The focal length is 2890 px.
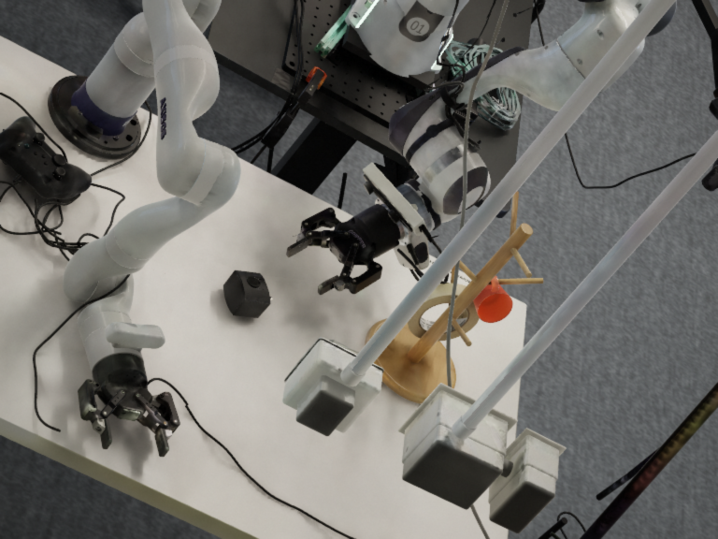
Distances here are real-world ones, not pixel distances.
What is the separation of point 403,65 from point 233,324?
679 mm

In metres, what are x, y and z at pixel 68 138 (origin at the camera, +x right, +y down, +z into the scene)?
(-0.452, -0.203, 4.497)

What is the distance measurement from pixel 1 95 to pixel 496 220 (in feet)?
6.352

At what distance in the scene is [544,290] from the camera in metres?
6.150

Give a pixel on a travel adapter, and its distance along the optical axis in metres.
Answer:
[246, 291], 4.423 metres

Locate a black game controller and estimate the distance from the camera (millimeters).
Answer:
[64, 181], 4365 millimeters

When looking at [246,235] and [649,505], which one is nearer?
[246,235]

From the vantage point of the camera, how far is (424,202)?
4549mm

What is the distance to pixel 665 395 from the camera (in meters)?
6.142

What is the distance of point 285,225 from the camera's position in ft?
15.260

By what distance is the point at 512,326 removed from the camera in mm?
4795

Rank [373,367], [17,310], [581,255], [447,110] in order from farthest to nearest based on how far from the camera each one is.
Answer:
1. [581,255]
2. [447,110]
3. [17,310]
4. [373,367]

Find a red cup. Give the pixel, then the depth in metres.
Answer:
(498, 301), 4.520 metres

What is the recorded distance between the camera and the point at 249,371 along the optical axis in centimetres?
439.0

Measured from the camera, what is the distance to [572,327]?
20.078 ft

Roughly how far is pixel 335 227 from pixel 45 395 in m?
0.633

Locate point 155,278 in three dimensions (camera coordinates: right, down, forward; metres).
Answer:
(-0.311, 0.014, 4.410)

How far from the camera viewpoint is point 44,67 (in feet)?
15.034

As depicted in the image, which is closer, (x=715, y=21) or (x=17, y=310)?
(x=17, y=310)

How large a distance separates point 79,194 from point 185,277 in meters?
0.207
